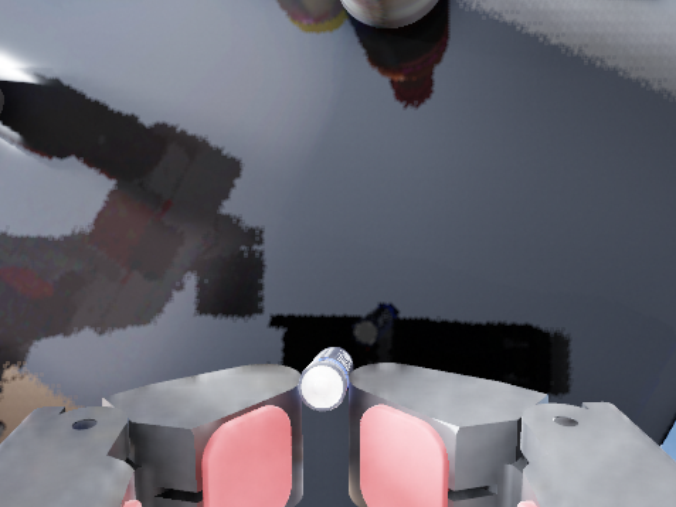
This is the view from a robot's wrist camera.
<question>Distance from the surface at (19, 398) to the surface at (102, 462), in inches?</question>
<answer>Just about 7.3 inches.</answer>
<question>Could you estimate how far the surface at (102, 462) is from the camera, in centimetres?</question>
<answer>It's about 14.0 centimetres away.</answer>
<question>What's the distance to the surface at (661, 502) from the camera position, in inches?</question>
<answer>About 5.0 inches.</answer>
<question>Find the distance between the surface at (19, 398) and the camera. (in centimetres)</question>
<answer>The camera is 29.7 centimetres from the surface at (19, 398).</answer>
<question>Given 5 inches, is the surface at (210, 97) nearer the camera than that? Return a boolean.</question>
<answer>False</answer>
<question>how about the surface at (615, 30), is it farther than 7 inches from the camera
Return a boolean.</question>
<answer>True</answer>
